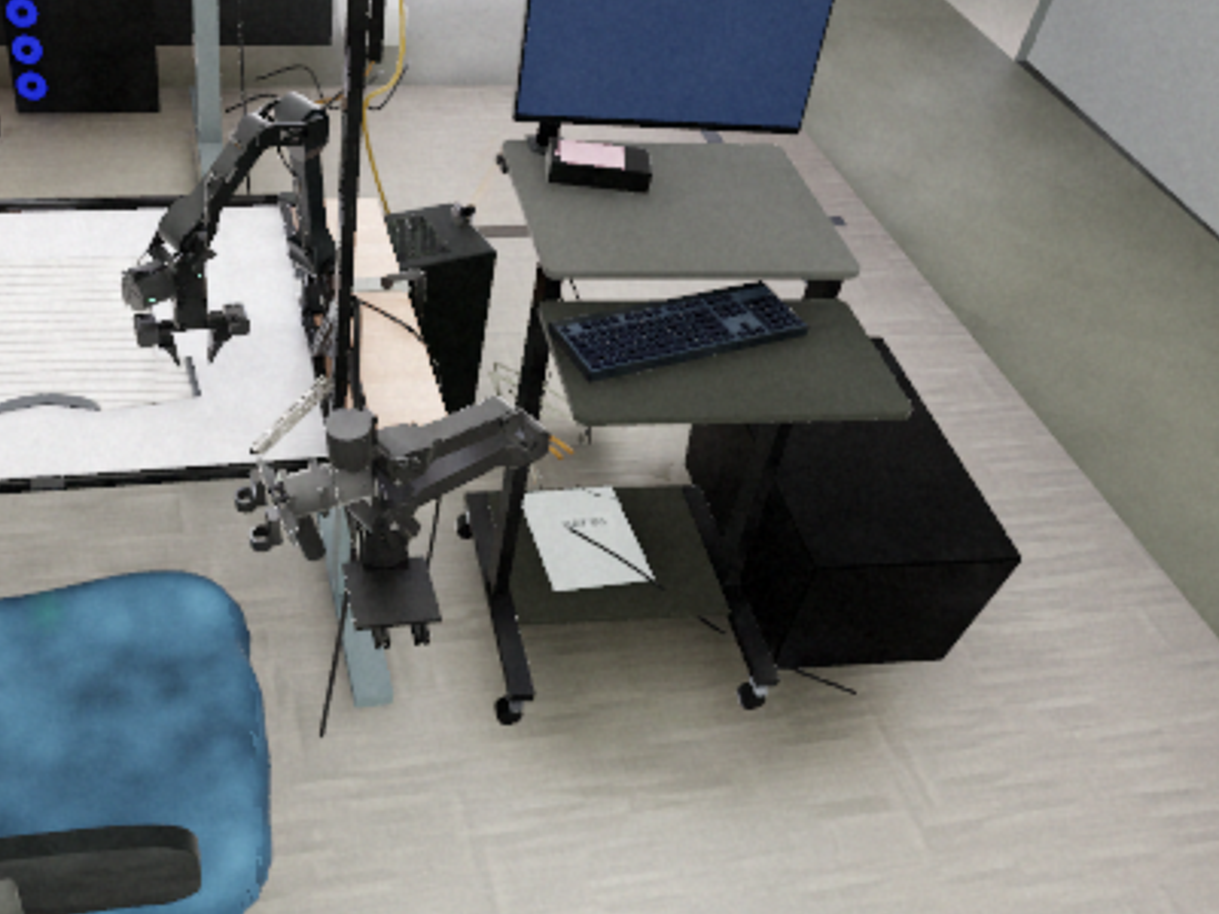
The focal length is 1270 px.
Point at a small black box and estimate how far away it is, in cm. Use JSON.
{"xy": [626, 162], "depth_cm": 235.3}
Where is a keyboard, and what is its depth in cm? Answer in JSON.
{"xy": [729, 327], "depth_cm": 217.9}
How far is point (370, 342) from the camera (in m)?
2.206
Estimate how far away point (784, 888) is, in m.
2.389
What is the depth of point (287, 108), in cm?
190.7
